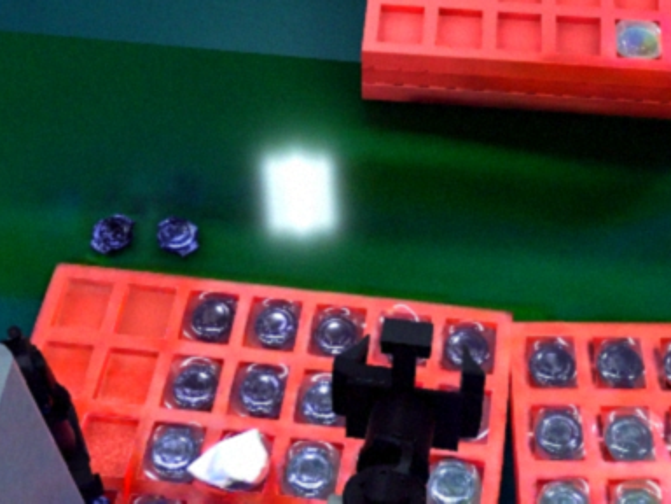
Query: i need the depth for the red tray at pixel <521, 405>
Report lengths in centimeters.
Result: ~127 cm
Query: i need the depth for the wrapped watch at pixel <554, 427>
Report lengths in centimeters.
Result: ~125 cm
Query: i need the depth for the surface at <228, 340>
Report lengths in centimeters.
Result: ~134 cm
